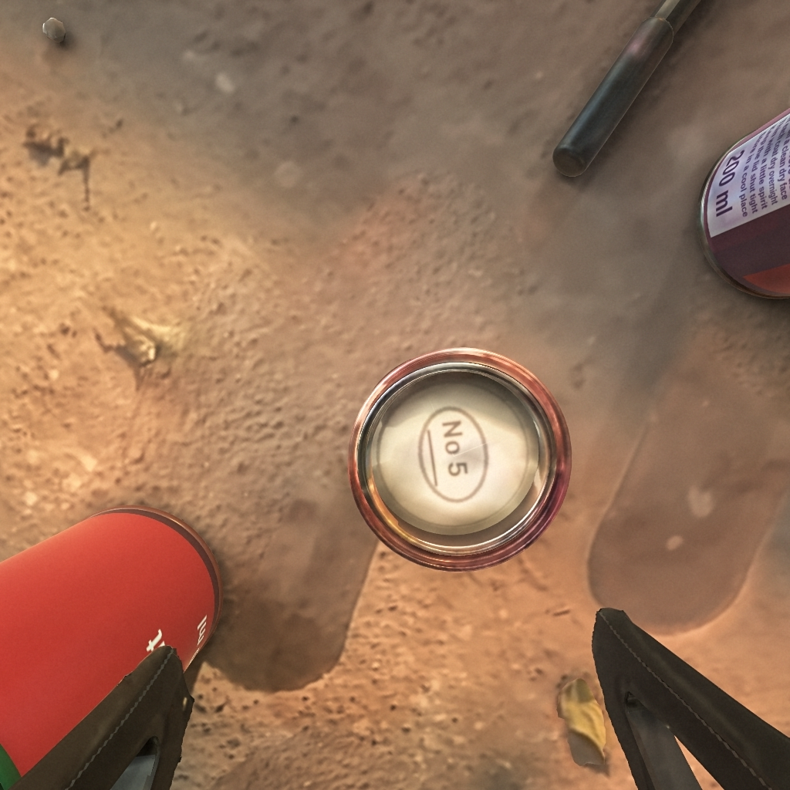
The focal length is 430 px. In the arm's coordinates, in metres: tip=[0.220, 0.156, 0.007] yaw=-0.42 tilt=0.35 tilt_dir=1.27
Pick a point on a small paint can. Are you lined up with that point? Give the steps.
Small paint can: at (457, 449)
Where the gripper would land: (393, 530)
Gap right in the picture ≈ 0.025 m
Gap up in the picture ≈ 0.027 m
Picture right, in the arm's axes = (cos(yaw), sin(yaw)) = (cos(-0.42), sin(-0.42)) = (0.913, -0.408)
Picture up, in the arm's axes = (-sin(yaw), cos(yaw)) = (0.408, 0.913)
Move = gap right × picture right + gap up × picture up = 0.025 × (0.913, -0.408) + 0.027 × (0.408, 0.913) = (0.034, 0.014) m
Target = tip + move = (0.220, 0.156) + (0.034, 0.014) = (0.254, 0.170) m
Distance to move = √(0.034² + 0.014²) = 0.037 m
Lined up (within 0.02 m)? 0.037 ≥ 0.02, so no
